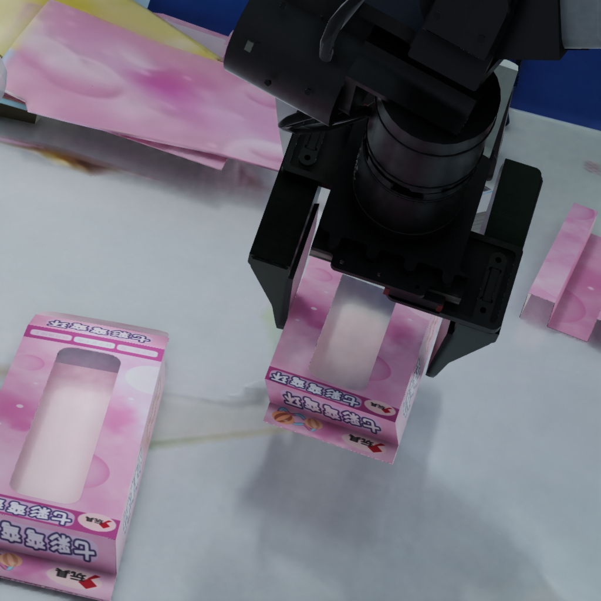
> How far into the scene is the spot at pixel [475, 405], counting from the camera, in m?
1.21 m
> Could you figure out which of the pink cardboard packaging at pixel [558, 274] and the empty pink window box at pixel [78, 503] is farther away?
the pink cardboard packaging
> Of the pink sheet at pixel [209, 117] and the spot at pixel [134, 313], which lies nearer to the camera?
the spot at pixel [134, 313]
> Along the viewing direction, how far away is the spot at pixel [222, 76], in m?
1.46 m
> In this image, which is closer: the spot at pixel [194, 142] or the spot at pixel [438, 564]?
the spot at pixel [438, 564]
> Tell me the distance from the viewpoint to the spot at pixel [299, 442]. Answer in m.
1.12 m
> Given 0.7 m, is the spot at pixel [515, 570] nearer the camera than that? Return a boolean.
false
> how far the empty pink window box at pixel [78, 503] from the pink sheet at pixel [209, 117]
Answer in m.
0.48 m
